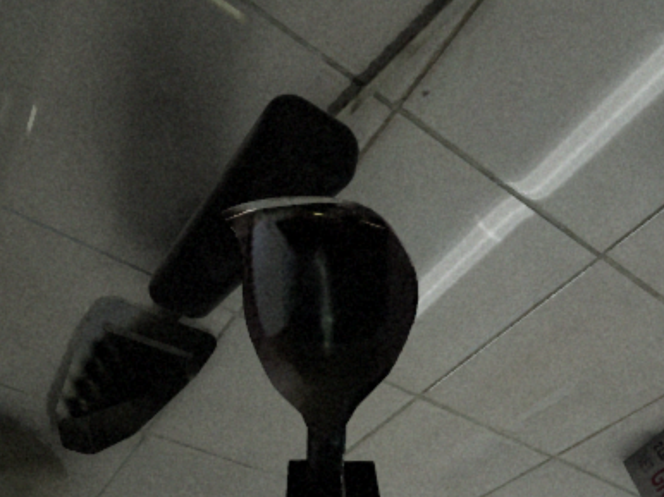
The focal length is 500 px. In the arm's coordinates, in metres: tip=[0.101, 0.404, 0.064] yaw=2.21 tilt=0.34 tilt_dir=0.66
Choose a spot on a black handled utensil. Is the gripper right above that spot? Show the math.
Black handled utensil: pixel (310, 153)
Where the gripper would land: (315, 228)
Error right in the image ~ -0.004 m
Error up in the image ~ 0.057 m
Image right, in the arm's axes = (cos(yaw), sin(yaw)) = (cos(2.21), sin(2.21)) = (-0.597, 0.803)
Image up, in the arm's axes = (-sin(yaw), cos(yaw)) = (-0.803, -0.597)
Move = error right * image right + error up * image up = -0.004 * (-0.597, 0.803) + 0.057 * (-0.803, -0.597) = (-0.043, -0.037) m
New position = tip + move = (0.101, 0.404) + (-0.043, -0.037) = (0.058, 0.367) m
Length of the move = sqrt((-0.043)**2 + (-0.037)**2) = 0.057 m
Lined up (within 0.02 m)? 0.057 >= 0.02, so no
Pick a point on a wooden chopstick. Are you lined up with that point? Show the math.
Wooden chopstick: pixel (346, 112)
Where the gripper would land: (315, 228)
Error right in the image ~ 0.009 m
Error up in the image ~ 0.048 m
Image right, in the arm's axes = (cos(yaw), sin(yaw)) = (cos(2.21), sin(2.21)) = (-0.597, 0.803)
Image up, in the arm's axes = (-sin(yaw), cos(yaw)) = (-0.803, -0.597)
Move = error right * image right + error up * image up = 0.009 * (-0.597, 0.803) + 0.048 * (-0.803, -0.597) = (-0.044, -0.021) m
New position = tip + move = (0.101, 0.404) + (-0.044, -0.021) = (0.057, 0.383) m
Length of the move = sqrt((-0.044)**2 + (-0.021)**2) = 0.049 m
Lined up (within 0.02 m)? 0.049 >= 0.02, so no
